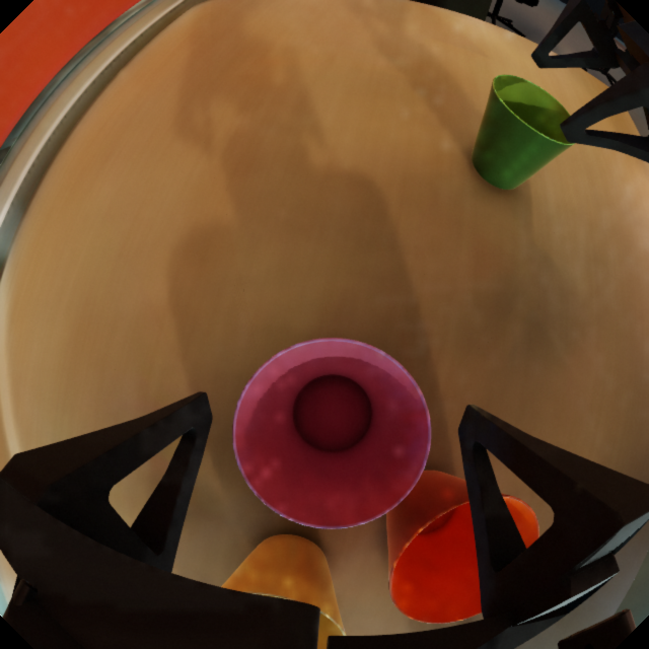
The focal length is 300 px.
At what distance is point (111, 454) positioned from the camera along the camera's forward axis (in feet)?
0.173

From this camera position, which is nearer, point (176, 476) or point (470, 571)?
point (176, 476)

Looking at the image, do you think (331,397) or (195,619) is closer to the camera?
(195,619)

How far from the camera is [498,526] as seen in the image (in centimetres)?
7.2

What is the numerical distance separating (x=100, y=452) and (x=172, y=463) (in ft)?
0.142

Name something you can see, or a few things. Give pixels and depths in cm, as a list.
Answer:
- green plastic cup (533, 115): 16.6 cm

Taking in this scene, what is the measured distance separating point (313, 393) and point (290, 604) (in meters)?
0.162

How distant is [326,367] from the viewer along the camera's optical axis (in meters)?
0.165

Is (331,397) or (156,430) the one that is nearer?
(156,430)

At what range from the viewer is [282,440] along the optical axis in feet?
0.506

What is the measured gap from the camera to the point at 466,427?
0.328ft

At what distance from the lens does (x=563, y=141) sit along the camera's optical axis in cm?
15.1

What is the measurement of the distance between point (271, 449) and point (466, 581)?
0.136 m

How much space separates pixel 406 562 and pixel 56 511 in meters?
0.176

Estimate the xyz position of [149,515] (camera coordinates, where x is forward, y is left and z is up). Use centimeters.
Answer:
(7.4, 5.9, -6.4)

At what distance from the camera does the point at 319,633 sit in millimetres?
110

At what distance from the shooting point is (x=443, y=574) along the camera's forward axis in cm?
12.2

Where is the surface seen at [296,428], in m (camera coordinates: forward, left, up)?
(0.183, 0.018, -0.066)
